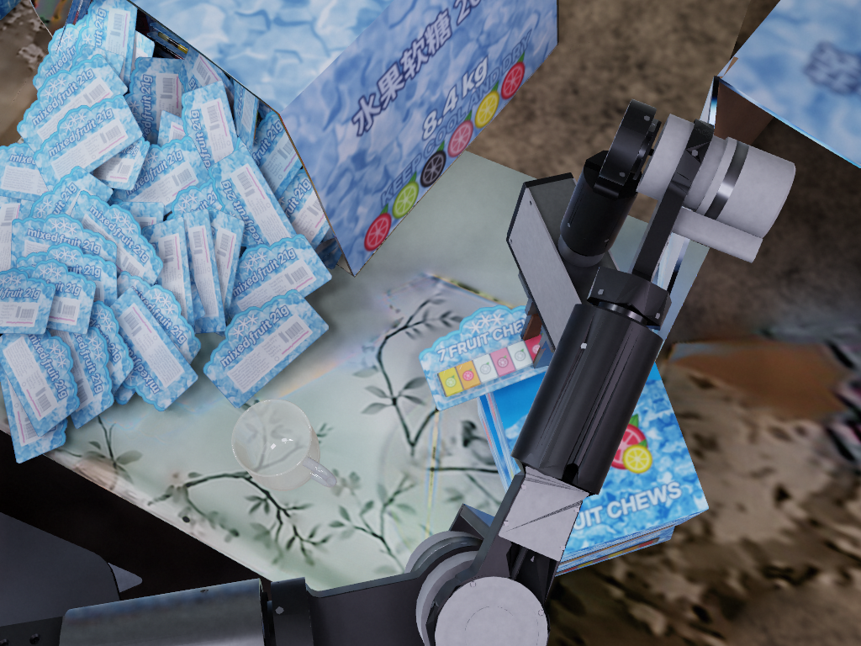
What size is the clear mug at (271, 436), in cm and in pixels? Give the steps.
Real size ≈ 10.3 cm
Opposite edges: (256, 403), (295, 488)
Size in pixels = sqrt((295 - 256)^2 + (488 - 403)^2) = 94 px
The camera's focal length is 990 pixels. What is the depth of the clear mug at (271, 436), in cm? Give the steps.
Depth = focal length * real size / size in pixels = 990 * 10.3 / 94 = 108.5 cm
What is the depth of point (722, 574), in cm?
105.2
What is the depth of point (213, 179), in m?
1.151
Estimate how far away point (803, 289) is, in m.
1.180
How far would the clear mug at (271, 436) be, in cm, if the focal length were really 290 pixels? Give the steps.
Depth = focal length * real size / size in pixels = 290 * 10.3 / 94 = 31.8 cm
